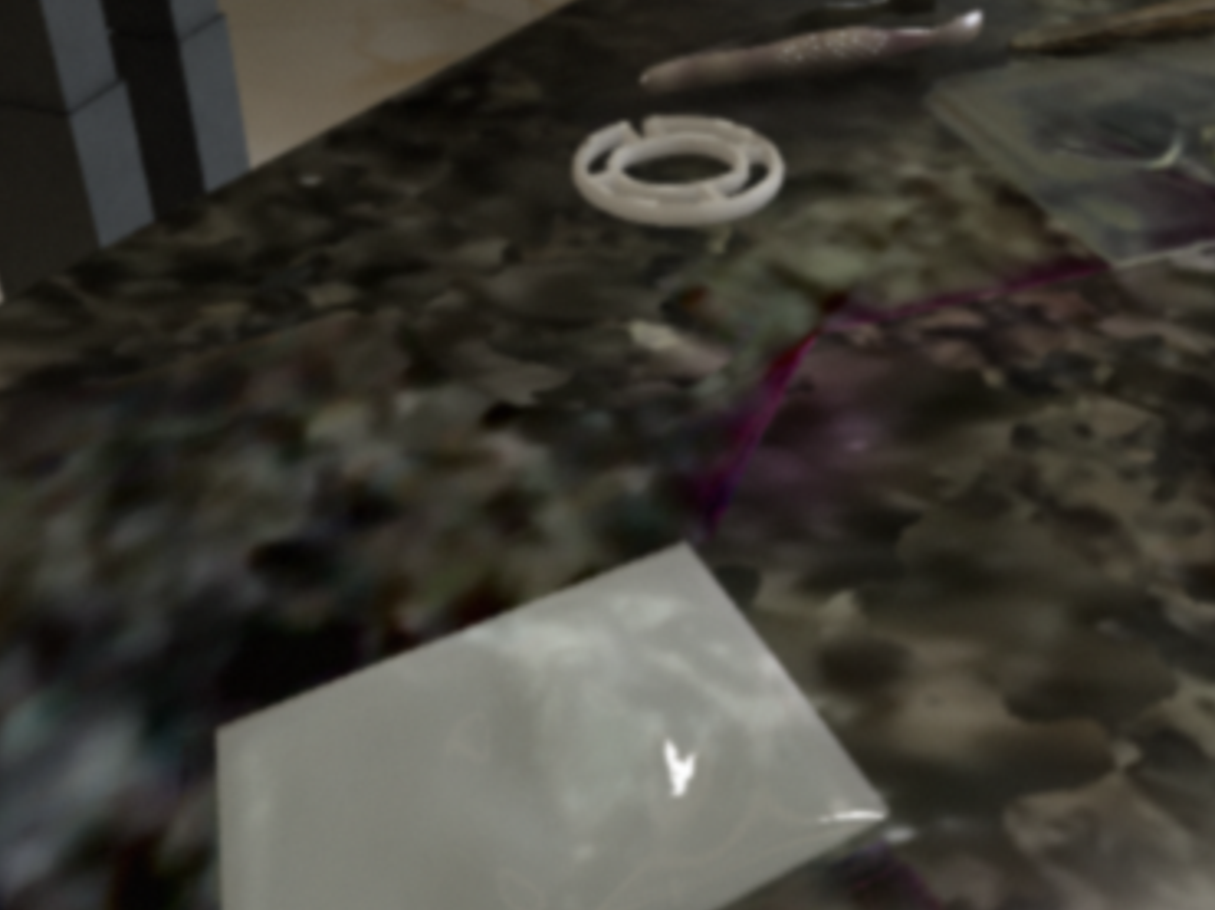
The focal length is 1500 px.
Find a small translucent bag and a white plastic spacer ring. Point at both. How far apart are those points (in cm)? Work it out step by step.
Small translucent bag: at (655, 780), depth ~ 14.3 cm
White plastic spacer ring: at (658, 208), depth ~ 23.1 cm
Difference in the image plane ~ 7.7 cm
Depth difference = 23.1 - 14.3 = 8.8 cm
Straight-line distance = sqrt(difference in the image plane**2 + depth difference**2) = sqrt(7.7**2 + 8.8**2) = 11.7 cm
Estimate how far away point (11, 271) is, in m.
0.794
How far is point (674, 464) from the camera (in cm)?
18.8
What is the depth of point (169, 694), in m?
0.159
